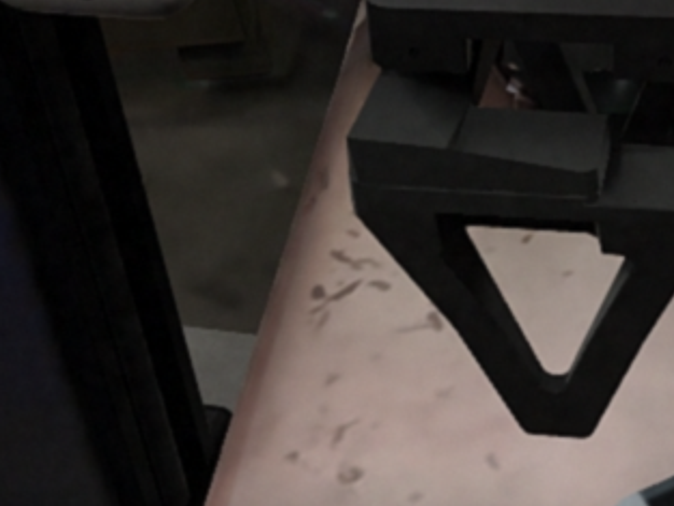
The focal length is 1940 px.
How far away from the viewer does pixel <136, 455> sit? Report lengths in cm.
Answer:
100.5 cm.
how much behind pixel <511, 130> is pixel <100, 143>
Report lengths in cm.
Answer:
59.7 cm.
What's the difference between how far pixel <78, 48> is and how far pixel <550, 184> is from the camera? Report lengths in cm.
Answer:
57.0 cm.
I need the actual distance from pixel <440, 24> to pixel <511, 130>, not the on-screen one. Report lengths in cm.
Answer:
2.3 cm.
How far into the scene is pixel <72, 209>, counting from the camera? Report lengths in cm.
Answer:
94.1 cm.
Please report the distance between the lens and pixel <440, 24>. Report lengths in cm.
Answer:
34.6 cm.
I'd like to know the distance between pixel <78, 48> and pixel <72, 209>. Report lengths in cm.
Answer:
8.1 cm.
